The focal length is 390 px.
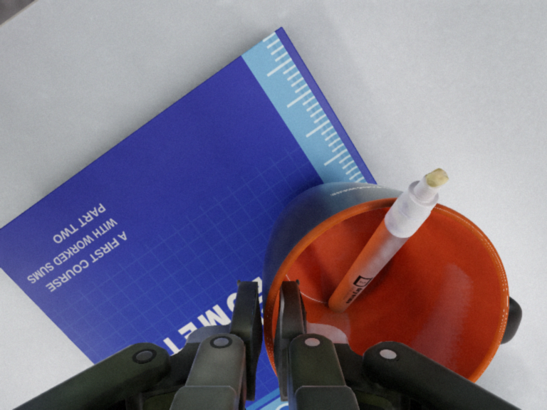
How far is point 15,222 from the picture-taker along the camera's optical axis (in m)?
0.221

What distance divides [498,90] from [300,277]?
7.37 inches

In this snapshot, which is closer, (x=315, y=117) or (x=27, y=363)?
(x=315, y=117)

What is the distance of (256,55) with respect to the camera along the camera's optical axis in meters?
0.209

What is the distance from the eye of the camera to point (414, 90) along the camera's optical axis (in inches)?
10.09

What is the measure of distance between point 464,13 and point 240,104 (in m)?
0.159

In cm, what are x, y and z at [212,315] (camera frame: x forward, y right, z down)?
(24.5, -3.9, 7.0)

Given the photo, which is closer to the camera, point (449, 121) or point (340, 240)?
point (340, 240)

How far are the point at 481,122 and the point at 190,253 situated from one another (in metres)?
0.213

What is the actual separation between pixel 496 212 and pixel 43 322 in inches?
13.22

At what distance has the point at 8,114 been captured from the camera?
0.240 metres

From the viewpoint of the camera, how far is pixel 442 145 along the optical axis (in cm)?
26.7

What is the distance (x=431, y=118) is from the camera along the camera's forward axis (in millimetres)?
262

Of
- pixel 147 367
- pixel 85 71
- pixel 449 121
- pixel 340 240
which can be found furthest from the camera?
pixel 449 121

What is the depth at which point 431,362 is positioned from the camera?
0.092m

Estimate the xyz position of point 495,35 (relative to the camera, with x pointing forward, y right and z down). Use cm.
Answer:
(25.2, 14.5, -11.0)

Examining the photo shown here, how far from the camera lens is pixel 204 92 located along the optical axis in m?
0.212

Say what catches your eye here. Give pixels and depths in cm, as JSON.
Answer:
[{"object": "white marker", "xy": [403, 210], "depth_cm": 11.3}]
